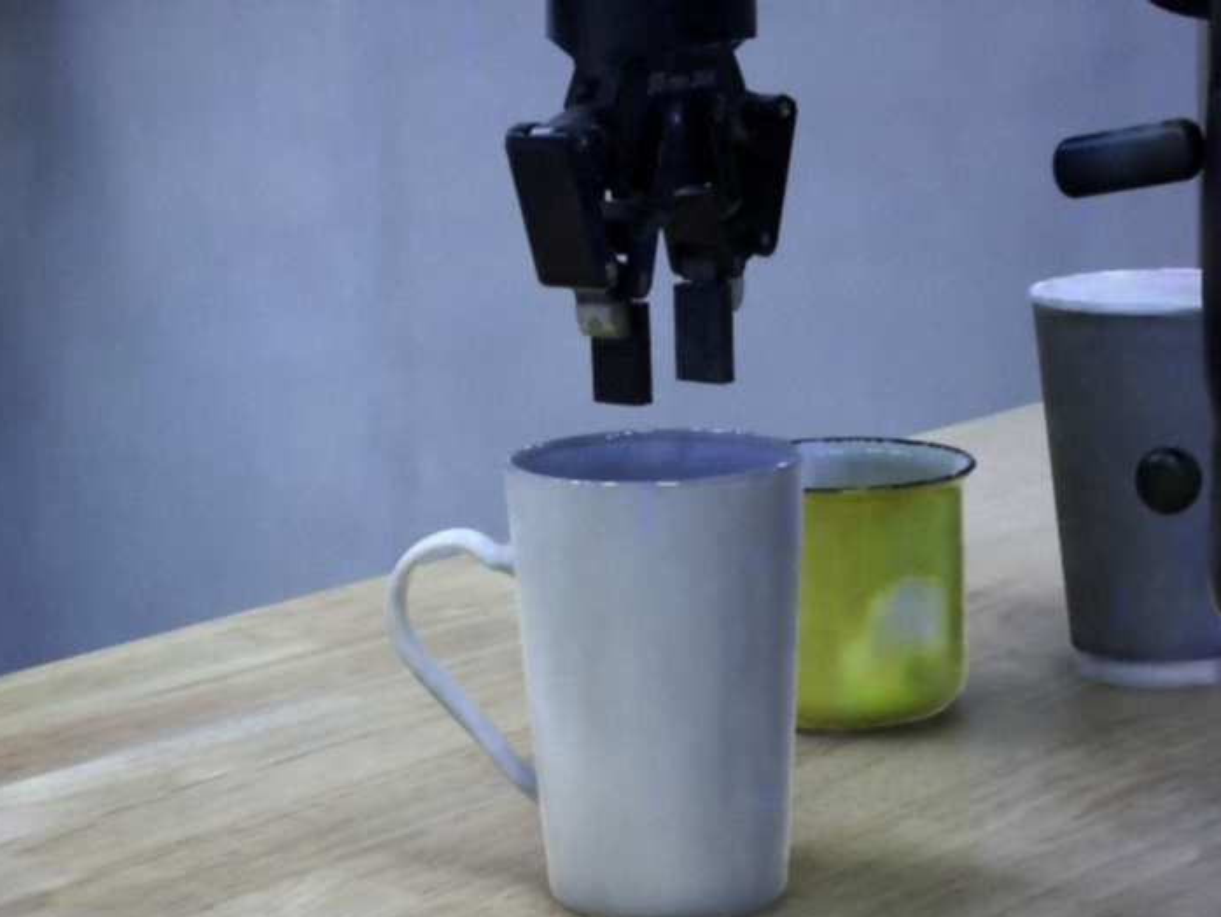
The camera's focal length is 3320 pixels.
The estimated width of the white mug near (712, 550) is 11 centimeters.
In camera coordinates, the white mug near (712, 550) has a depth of 90 centimeters.
